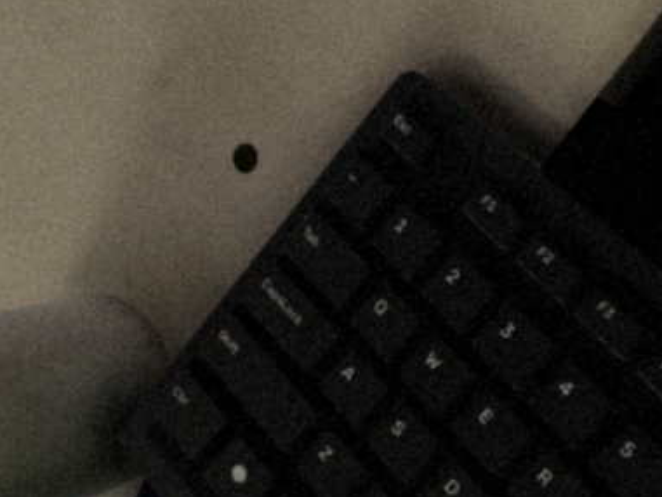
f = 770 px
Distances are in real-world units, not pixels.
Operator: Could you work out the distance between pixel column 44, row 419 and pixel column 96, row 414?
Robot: It comes to 18 mm.
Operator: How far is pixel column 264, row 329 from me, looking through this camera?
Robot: Approximately 228 mm.
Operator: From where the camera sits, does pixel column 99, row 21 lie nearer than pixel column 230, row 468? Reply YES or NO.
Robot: NO
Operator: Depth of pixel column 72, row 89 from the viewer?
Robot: Depth: 293 mm.
